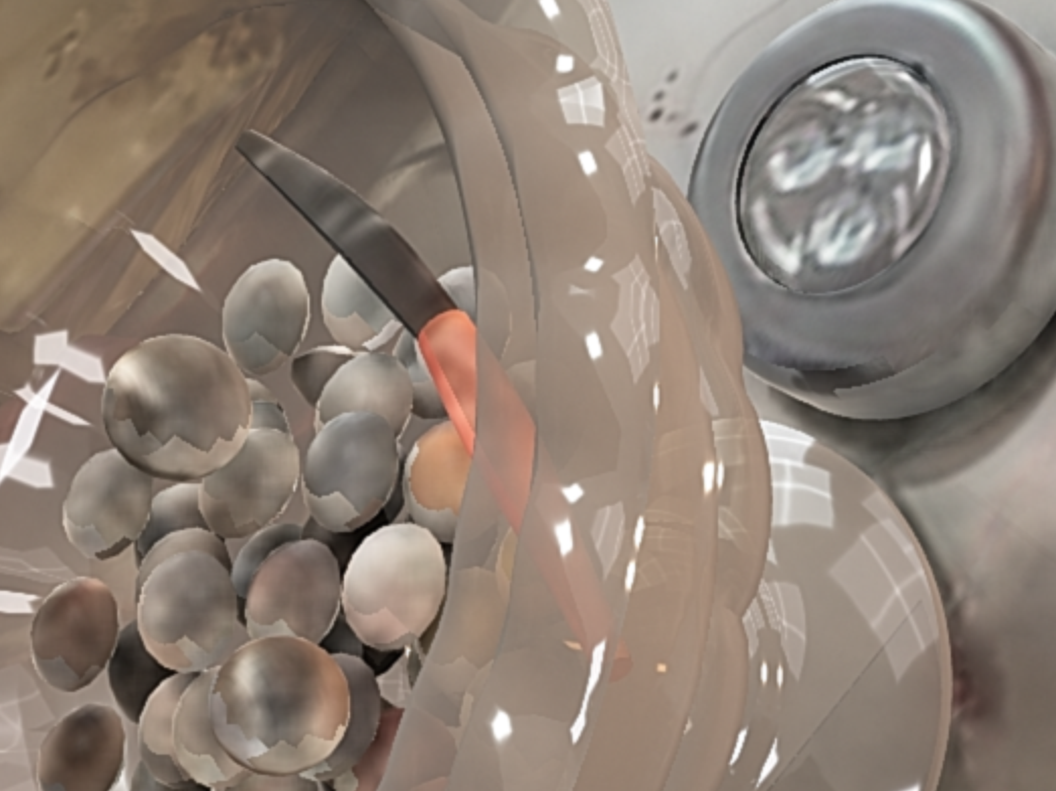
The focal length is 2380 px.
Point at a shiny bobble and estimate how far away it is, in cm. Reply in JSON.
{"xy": [278, 696], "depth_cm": 28.5}
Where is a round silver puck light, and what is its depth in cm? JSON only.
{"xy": [949, 219], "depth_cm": 37.2}
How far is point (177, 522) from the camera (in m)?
0.35
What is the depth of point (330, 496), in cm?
32.1
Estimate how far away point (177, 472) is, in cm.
31.4
